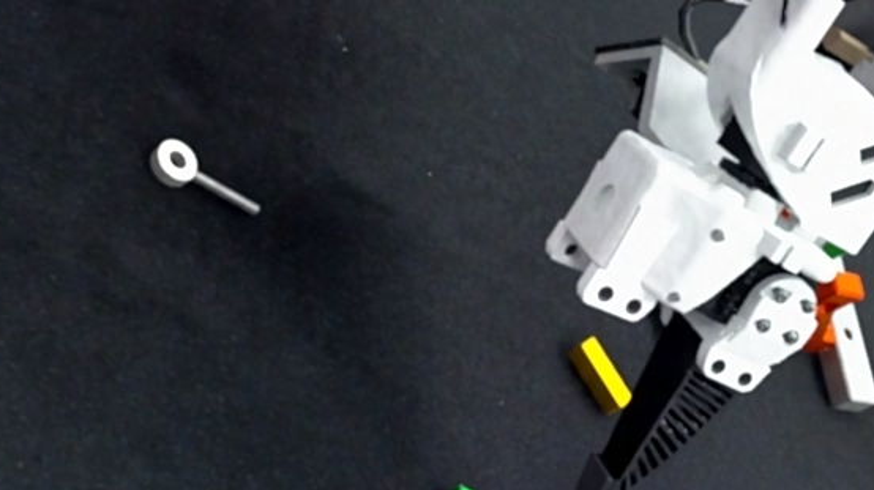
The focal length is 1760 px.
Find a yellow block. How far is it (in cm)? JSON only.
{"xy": [593, 374], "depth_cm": 61.3}
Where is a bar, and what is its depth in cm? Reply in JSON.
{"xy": [849, 363], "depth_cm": 70.9}
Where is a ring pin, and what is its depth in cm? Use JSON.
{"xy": [161, 161], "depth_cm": 52.1}
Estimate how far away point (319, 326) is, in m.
0.546
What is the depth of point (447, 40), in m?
0.635
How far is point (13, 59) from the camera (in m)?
0.506
